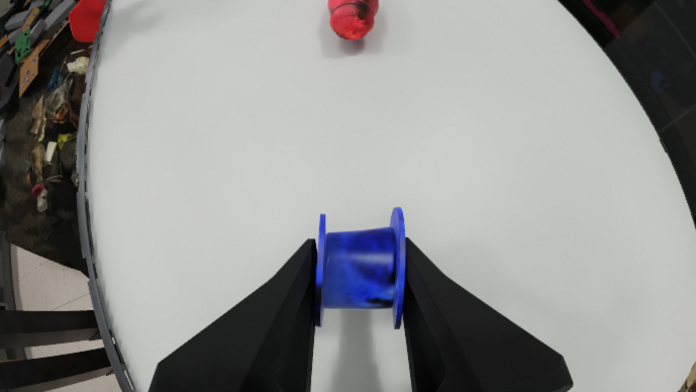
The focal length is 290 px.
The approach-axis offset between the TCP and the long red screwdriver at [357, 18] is 12 centimetres.
